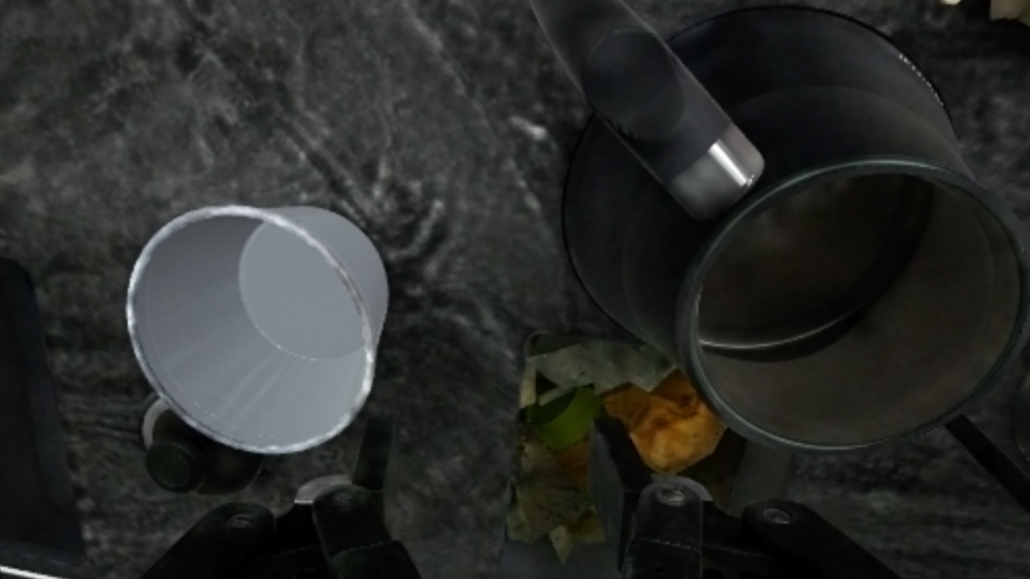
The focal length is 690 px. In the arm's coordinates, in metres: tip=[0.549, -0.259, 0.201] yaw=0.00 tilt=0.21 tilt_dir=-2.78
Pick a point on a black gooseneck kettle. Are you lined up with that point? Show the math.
Black gooseneck kettle: pixel (812, 254)
Where the gripper would land: (544, 256)
Error right in the picture ≈ 0.114 m
Error up in the picture ≈ 0.016 m
Picture right, in the arm's axes = (cos(yaw), sin(yaw)) = (cos(0.00), sin(0.00)) = (1.000, 0.000)
Picture up, in the arm's axes = (-sin(yaw), cos(yaw)) = (0.000, 1.000)
Move = error right × picture right + error up × picture up = 0.114 × (1.000, 0.000) + 0.016 × (0.000, 1.000) = (0.114, 0.016) m
Target = tip + move = (0.549, -0.259) + (0.114, 0.016) = (0.663, -0.243) m
Length of the move = √(0.114² + 0.016²) = 0.115 m
Lined up (within 0.02 m)? 0.115 ≥ 0.02, so no
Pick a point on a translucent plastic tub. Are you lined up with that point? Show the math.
Translucent plastic tub: pixel (217, 326)
Where the gripper would land: (544, 256)
Error right in the picture ≈ -0.169 m
Error up in the picture ≈ -0.041 m
Picture right, in the arm's axes = (cos(yaw), sin(yaw)) = (cos(0.00), sin(0.00)) = (1.000, 0.000)
Picture up, in the arm's axes = (-sin(yaw), cos(yaw)) = (0.000, 1.000)
Move = error right × picture right + error up × picture up = -0.169 × (1.000, 0.000) + (-0.041) × (0.000, 1.000) = (-0.169, -0.041) m
Target = tip + move = (0.549, -0.259) + (-0.169, -0.041) = (0.380, -0.300) m
Length of the move = √((-0.169)² + (-0.041)²) = 0.174 m
Lined up (within 0.02 m)? 0.174 ≥ 0.02, so no
